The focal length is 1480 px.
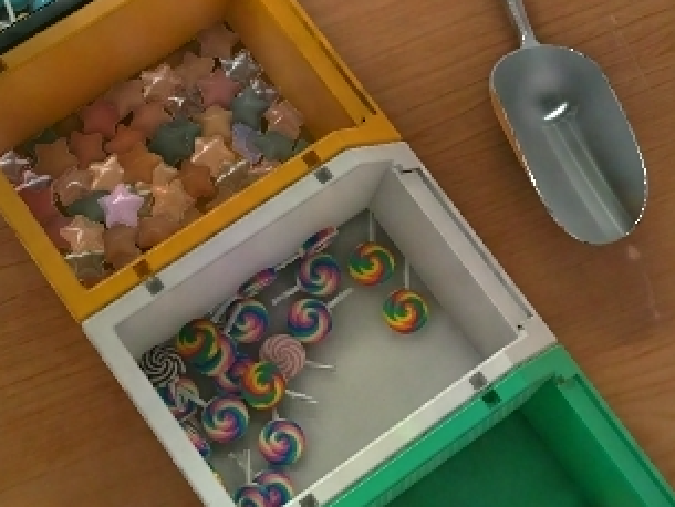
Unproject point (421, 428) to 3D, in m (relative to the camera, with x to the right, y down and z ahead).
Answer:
(0.035, 0.073, 0.620)

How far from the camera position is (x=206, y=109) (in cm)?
72.6

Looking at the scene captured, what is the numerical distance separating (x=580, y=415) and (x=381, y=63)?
0.21 metres

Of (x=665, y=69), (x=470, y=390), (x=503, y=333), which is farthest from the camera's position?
(x=665, y=69)

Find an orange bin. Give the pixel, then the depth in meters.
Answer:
(32, 94), 0.678 meters

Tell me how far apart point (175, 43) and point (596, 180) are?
217mm

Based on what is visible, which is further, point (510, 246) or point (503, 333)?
point (510, 246)

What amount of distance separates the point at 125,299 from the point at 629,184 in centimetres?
24.7

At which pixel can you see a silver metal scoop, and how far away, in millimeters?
(609, 182), 712 millimeters

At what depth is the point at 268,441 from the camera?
68.1 centimetres

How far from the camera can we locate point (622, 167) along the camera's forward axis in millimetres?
710

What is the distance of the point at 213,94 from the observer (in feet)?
2.37

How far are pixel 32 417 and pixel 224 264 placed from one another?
0.12 m

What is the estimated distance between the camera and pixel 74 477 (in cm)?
67.7

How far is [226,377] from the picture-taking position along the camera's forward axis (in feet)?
2.25

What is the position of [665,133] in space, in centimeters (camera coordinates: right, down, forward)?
(16.8, -6.1, 76.0)

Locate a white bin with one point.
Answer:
(379, 397)

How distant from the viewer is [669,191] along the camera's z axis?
29.57 inches

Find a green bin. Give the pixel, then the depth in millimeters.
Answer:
[523,435], 700 millimeters

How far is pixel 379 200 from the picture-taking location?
0.71m

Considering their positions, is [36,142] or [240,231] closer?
[240,231]
